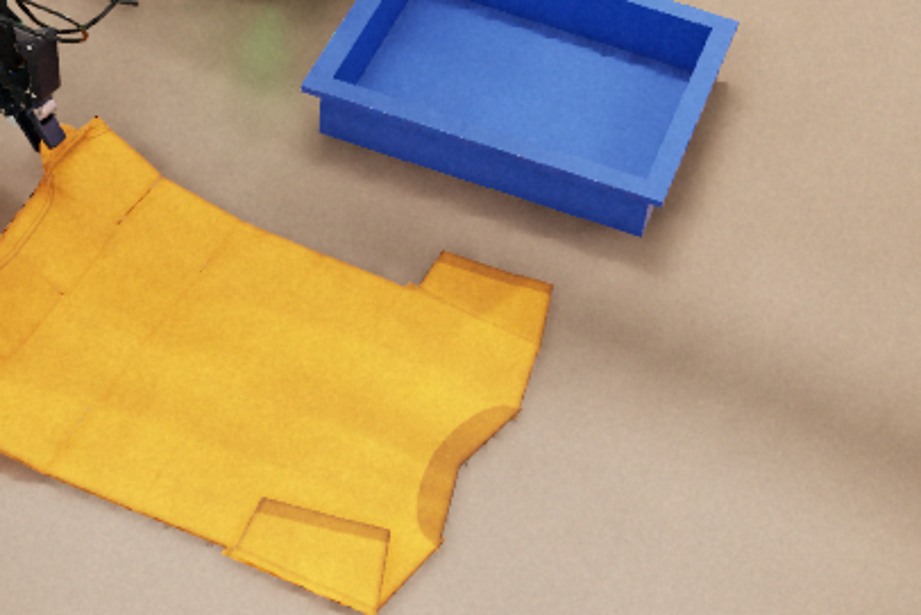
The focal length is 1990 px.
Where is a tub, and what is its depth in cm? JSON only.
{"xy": [475, 80], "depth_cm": 195.5}
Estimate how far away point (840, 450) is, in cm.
172.7
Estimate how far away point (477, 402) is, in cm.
168.9
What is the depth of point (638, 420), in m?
1.71
